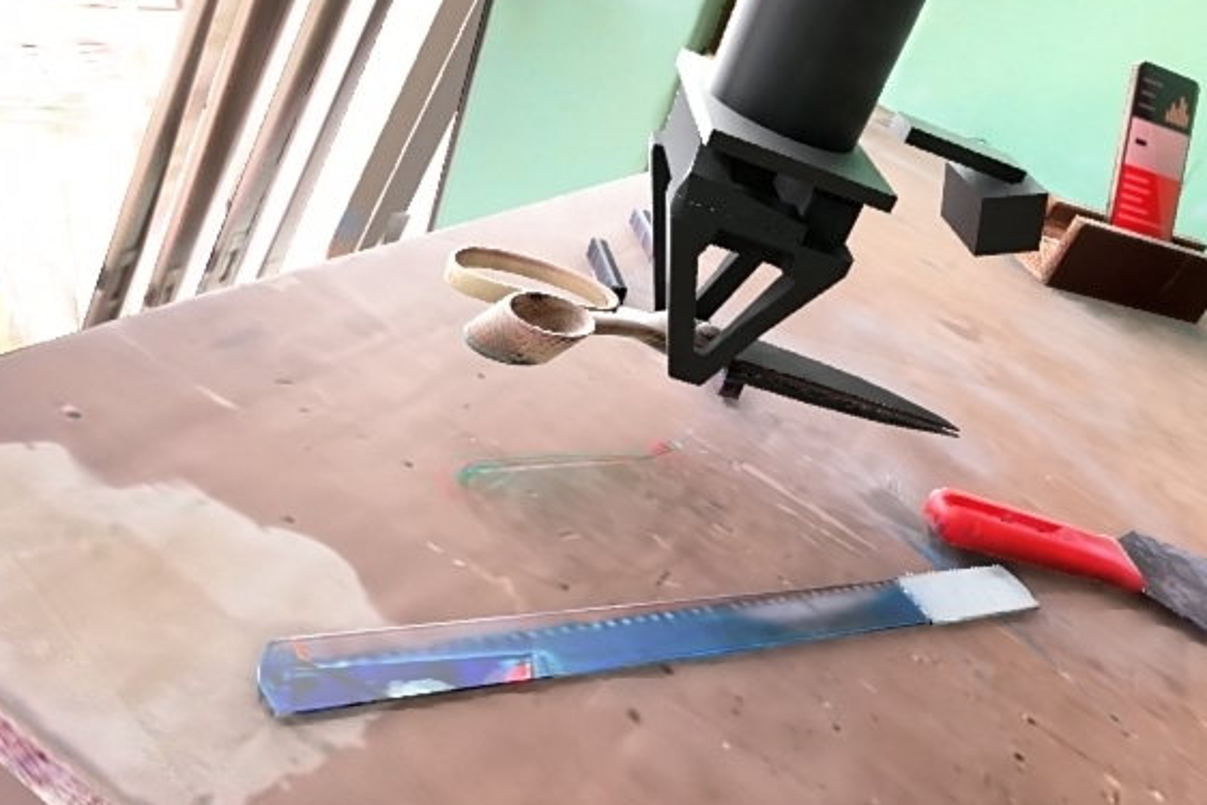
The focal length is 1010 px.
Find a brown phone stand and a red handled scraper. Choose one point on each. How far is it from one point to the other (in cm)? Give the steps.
Brown phone stand: pixel (1175, 277), depth ~ 88.6 cm
Red handled scraper: pixel (1186, 576), depth ~ 49.6 cm
Offset across the image ~ 30.1 cm
Depth offset = 88.6 - 49.6 = 39.0 cm
Straight-line distance = sqrt(offset across the image**2 + depth offset**2) = sqrt(30.1**2 + 39.0**2) = 49.3 cm
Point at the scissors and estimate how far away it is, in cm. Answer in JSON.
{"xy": [557, 320], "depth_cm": 37.5}
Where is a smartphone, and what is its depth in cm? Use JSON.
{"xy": [1130, 198], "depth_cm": 86.9}
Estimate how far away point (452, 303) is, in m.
0.468
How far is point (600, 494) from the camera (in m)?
0.385
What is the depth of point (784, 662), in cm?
34.3
